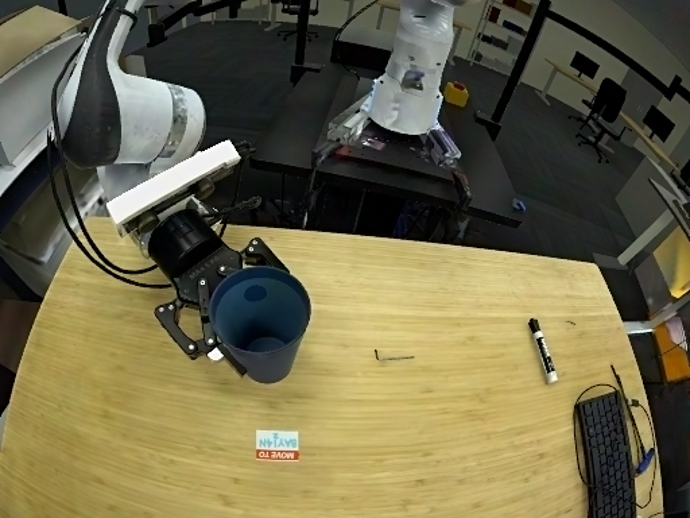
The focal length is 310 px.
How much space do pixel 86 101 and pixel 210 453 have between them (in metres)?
0.391

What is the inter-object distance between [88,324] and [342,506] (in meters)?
0.444

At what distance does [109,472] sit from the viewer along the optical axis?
0.238m

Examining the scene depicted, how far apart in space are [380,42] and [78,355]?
4.176 ft

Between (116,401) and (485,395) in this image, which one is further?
(485,395)

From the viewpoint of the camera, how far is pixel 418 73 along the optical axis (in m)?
0.495

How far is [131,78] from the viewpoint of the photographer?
0.686 ft

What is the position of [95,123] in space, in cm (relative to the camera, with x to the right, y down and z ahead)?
(-21.2, -11.5, 18.0)

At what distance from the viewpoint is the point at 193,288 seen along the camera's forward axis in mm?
278

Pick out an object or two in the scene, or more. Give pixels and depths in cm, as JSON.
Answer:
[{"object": "black marker", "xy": [538, 337], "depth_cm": 44.6}, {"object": "dark blue cup", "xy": [245, 298], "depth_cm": 28.7}, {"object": "black keyboard", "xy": [604, 426], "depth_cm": 34.0}, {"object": "emergency stop box", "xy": [457, 96], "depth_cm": 86.7}]

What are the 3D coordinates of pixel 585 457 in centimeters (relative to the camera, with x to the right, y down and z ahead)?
(39.6, 32.8, 31.7)

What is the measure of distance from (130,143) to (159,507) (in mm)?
407

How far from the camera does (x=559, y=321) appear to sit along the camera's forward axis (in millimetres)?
492

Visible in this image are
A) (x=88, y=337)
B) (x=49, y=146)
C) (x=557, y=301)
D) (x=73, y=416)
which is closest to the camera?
(x=49, y=146)

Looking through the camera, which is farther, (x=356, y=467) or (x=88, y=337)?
(x=88, y=337)

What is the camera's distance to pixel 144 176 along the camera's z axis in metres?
0.285

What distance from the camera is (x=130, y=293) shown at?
0.398 m

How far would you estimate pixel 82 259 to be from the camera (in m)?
0.413
